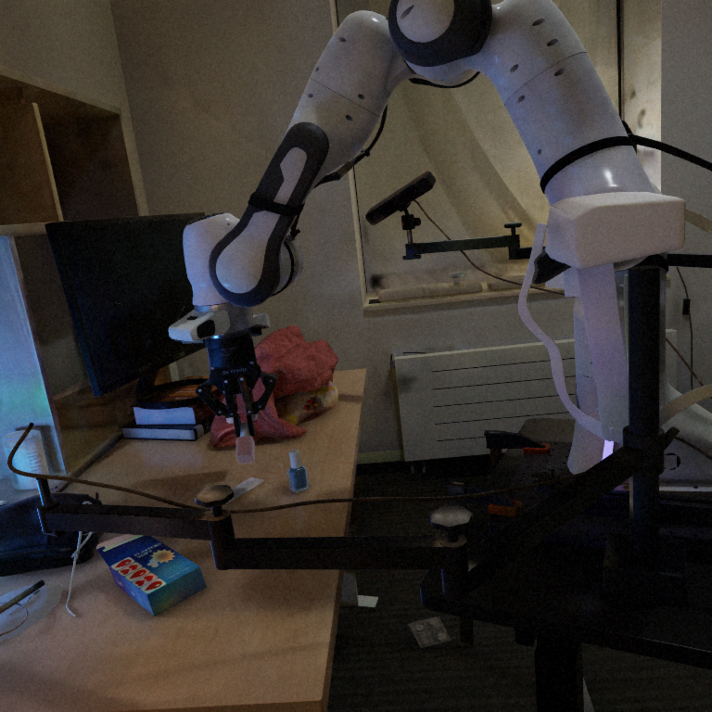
distance camera to the point at (499, 12): 74.0cm
distance camera to the clear oval sheet @ (13, 626): 75.7cm
measured depth of the rolled towel @ (464, 289): 266.3cm
Distance (the rolled towel @ (464, 289), the book @ (182, 431)): 162.0cm
the point at (221, 576) depth (from camera): 82.2cm
